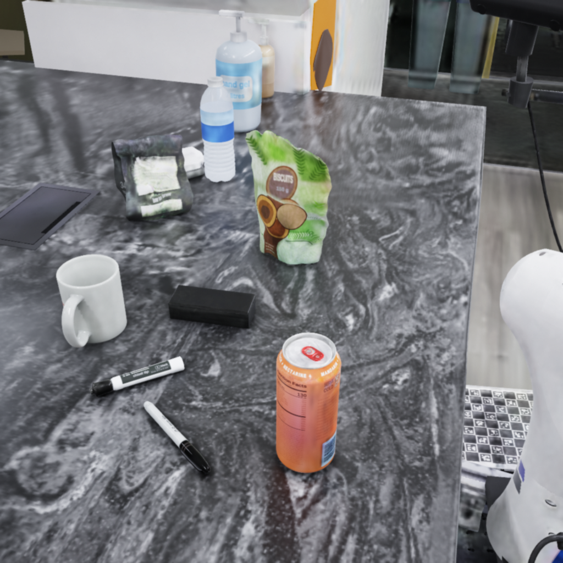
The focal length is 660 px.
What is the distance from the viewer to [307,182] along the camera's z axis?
1.00m

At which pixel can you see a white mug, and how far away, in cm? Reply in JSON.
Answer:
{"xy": [98, 293], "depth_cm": 87.8}

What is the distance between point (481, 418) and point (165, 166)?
702 mm

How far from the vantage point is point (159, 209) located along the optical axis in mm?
1197

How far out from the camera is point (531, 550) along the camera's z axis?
79.1cm

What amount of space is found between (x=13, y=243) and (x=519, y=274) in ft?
2.73

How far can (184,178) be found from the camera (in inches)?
47.67

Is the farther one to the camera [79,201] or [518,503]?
[79,201]

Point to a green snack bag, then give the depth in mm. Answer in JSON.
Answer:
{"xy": [285, 184], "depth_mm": 1020}

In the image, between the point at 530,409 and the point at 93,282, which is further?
the point at 530,409

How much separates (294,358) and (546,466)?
31.6 cm

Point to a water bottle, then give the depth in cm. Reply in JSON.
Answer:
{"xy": [217, 126], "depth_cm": 126.1}

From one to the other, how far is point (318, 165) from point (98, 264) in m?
0.35

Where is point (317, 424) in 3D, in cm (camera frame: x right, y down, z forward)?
(3.7, 14.9, 68.9)

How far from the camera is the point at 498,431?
1.09 m

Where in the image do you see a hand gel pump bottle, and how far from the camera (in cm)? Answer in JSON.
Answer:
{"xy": [246, 69], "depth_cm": 145.7}

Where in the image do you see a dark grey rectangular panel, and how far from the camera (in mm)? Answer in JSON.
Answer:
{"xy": [50, 200], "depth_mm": 1263}

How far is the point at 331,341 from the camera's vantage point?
0.68 metres

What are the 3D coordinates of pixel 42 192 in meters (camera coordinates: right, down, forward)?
(-0.465, -0.172, 1.291)

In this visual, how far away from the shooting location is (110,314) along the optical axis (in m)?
0.91

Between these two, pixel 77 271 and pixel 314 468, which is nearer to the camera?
pixel 314 468

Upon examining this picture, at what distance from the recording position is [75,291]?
871mm

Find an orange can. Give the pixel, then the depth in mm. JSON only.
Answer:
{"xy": [304, 410], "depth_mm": 676}
